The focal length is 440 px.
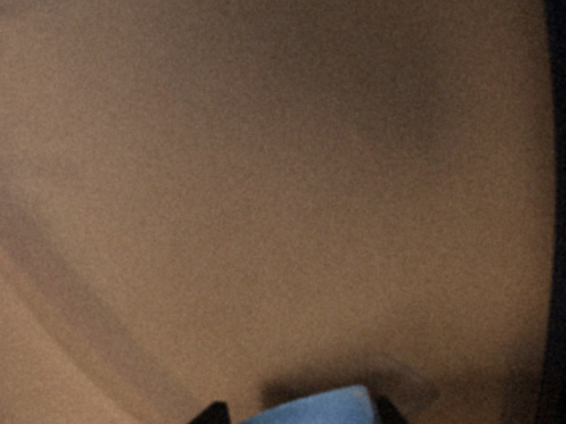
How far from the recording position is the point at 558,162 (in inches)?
3.13

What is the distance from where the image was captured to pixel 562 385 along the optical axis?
87mm

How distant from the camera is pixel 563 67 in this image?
6.9 cm

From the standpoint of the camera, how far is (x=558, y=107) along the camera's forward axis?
0.248ft
